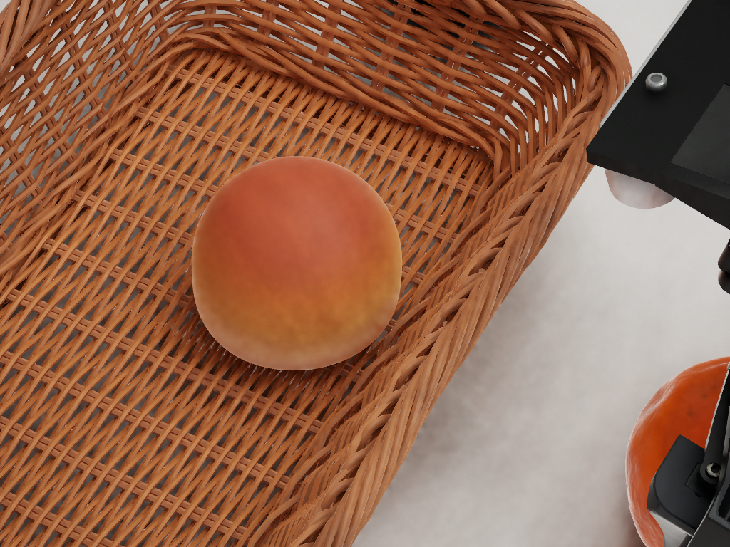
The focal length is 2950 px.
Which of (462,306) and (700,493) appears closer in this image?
(700,493)

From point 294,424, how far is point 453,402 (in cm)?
6.1

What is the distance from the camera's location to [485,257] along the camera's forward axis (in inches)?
35.81

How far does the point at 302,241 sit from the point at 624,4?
219mm

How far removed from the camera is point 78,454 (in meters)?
0.922

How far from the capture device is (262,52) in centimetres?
102.7

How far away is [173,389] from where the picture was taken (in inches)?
36.99

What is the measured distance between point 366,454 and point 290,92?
19.9cm

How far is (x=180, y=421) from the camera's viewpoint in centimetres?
93.2

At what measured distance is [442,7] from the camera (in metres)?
0.998

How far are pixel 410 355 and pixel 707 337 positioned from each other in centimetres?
14.1

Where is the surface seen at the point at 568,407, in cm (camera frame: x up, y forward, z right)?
(-4.4, 96.4, 6.6)

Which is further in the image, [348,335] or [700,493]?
[348,335]

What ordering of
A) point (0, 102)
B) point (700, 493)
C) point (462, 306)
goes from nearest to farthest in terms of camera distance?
1. point (700, 493)
2. point (462, 306)
3. point (0, 102)

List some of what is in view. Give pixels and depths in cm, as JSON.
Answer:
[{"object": "orange brown wicker basket", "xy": [388, 424], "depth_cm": 86.7}]

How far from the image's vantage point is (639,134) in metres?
0.810

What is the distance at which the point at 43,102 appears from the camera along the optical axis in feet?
3.219

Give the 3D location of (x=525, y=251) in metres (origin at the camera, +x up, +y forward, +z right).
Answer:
(0.007, 0.906, 0.049)
